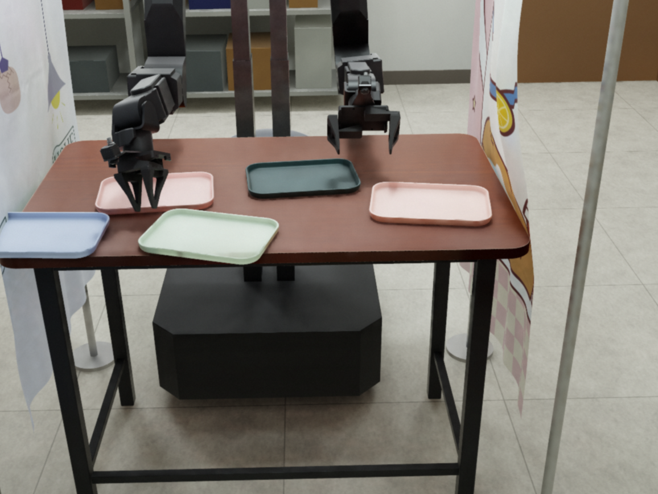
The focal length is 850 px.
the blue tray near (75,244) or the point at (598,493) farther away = point at (598,493)
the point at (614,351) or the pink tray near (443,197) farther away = point at (614,351)
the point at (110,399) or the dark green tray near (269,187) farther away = point at (110,399)
